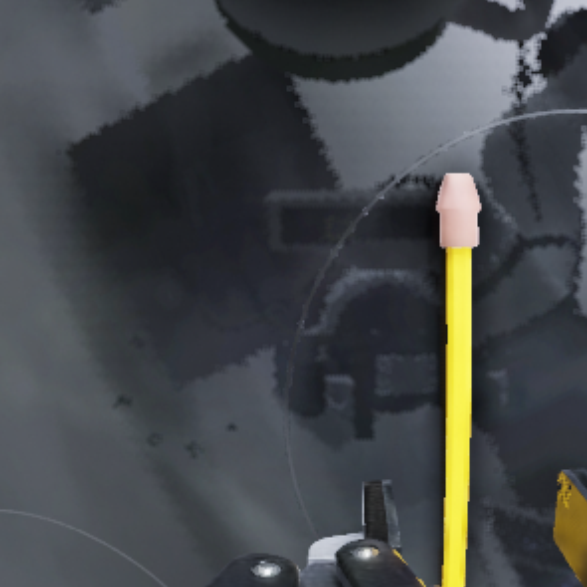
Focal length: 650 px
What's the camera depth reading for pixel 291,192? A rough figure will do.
20cm
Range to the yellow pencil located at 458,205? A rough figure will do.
19cm
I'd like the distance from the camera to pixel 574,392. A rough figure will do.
20cm
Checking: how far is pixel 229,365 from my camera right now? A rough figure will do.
21cm
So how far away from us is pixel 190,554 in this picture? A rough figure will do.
22cm
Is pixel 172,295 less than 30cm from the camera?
Yes
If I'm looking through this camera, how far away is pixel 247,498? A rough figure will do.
21cm
